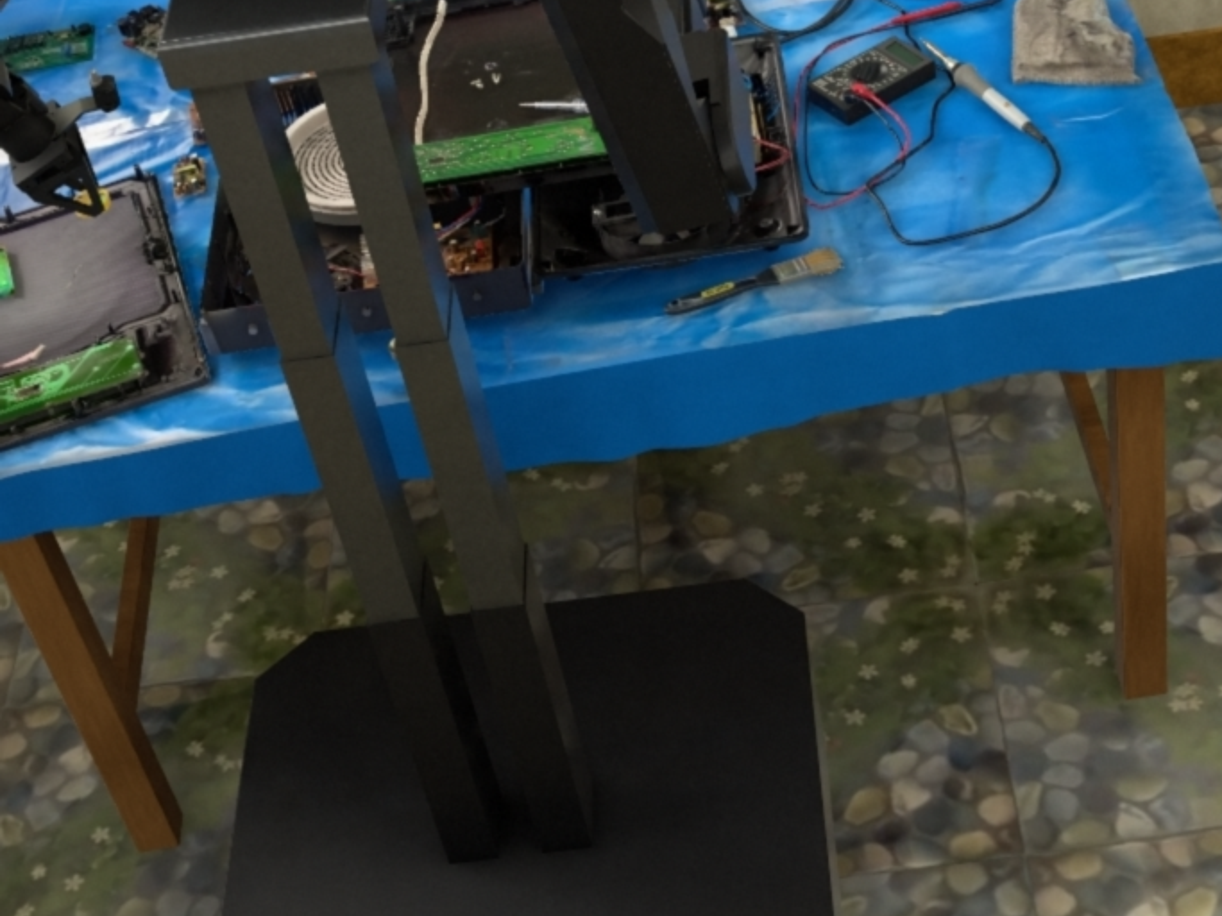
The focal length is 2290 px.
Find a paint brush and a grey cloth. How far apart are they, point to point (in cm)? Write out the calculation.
Paint brush: pixel (811, 265), depth ≈ 222.2 cm
Grey cloth: pixel (1077, 56), depth ≈ 240.6 cm
Offset across the image ≈ 37.0 cm
Depth offset = 240.6 - 222.2 = 18.4 cm
Total distance = √(offset across the image² + depth offset²) = √(37.0² + 18.4²) = 41.3 cm
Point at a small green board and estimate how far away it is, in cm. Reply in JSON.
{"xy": [31, 58], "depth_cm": 274.2}
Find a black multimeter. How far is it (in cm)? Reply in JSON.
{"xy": [913, 68], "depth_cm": 242.1}
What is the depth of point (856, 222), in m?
2.277
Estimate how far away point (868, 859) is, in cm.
251.4
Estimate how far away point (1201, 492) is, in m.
2.860
